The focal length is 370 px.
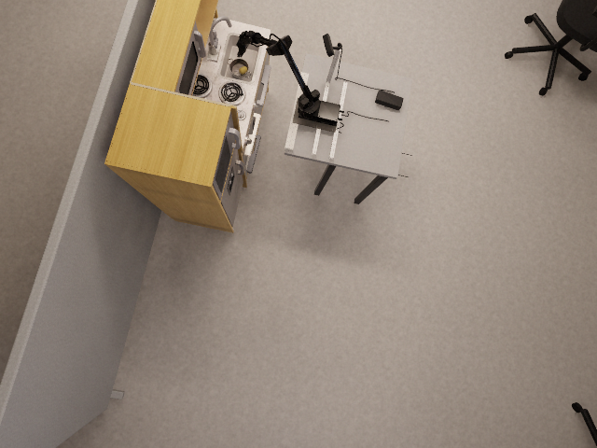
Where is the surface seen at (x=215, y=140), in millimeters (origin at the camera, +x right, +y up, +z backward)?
(-301, 301, -1344)

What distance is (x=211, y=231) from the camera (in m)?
2.334

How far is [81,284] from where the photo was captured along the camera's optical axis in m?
1.478

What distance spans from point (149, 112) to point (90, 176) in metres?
0.327

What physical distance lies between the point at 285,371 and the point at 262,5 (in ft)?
8.151

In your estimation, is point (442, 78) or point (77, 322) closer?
point (77, 322)

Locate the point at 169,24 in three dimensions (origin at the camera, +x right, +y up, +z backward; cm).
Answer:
(-48.8, 75.2, -140.8)

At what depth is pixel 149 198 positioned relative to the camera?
1749 mm

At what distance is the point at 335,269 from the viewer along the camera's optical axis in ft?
7.764

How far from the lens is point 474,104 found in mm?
2675

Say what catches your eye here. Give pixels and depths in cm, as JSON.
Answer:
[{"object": "microwave door", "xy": [190, 71], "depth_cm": 153.4}, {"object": "black rectangular block", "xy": [392, 102], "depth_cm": 182.3}, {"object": "gray fridge door", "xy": [227, 202], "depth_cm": 178.2}, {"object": "appliance door", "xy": [220, 176], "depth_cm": 145.9}]

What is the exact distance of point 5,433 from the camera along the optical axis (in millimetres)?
1186

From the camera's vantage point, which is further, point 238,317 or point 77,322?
point 238,317

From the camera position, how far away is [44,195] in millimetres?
2276

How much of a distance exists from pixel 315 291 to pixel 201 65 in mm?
1429

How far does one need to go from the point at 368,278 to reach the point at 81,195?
1.669m

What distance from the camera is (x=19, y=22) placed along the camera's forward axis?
2.457m

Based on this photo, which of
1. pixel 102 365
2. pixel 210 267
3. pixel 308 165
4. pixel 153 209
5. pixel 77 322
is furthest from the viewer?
pixel 308 165
